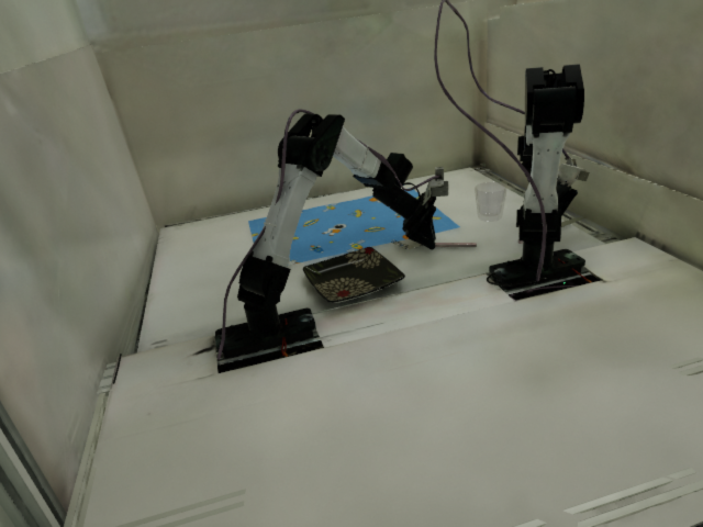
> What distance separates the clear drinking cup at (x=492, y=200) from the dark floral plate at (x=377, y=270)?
40.0 cm.
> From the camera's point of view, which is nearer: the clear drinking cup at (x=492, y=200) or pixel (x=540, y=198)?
Pixel (x=540, y=198).
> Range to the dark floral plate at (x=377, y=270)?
117.1 cm.
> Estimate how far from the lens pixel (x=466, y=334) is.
93.7 cm.
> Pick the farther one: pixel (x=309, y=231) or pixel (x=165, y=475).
Pixel (x=309, y=231).
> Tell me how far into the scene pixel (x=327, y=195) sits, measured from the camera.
169.3 cm.
